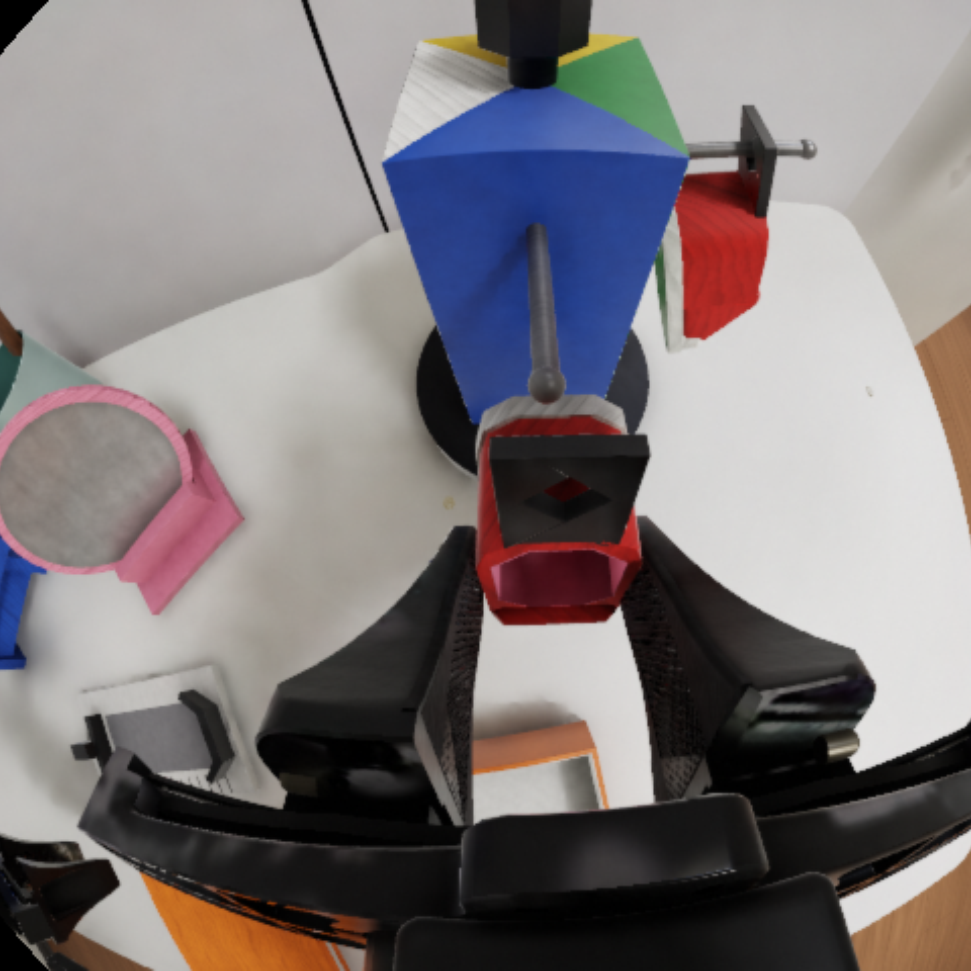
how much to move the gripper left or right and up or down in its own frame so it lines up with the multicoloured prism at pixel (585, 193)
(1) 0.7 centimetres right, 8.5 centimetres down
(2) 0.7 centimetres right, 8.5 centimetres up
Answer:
2
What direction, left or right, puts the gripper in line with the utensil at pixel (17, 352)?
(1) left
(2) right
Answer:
1
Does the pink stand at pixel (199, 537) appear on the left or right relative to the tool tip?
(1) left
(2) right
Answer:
1
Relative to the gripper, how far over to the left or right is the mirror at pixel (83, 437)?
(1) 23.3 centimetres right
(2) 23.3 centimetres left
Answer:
2
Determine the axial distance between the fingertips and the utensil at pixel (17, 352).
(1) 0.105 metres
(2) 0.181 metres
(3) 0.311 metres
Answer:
1
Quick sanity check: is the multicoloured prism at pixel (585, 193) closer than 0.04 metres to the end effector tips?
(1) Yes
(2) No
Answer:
2
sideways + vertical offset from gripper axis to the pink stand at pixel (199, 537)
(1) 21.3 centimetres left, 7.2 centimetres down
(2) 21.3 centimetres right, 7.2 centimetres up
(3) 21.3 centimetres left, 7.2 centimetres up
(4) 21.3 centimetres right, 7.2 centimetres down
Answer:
1
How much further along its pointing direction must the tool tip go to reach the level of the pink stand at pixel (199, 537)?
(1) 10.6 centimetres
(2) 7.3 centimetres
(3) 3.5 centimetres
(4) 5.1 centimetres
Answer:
1
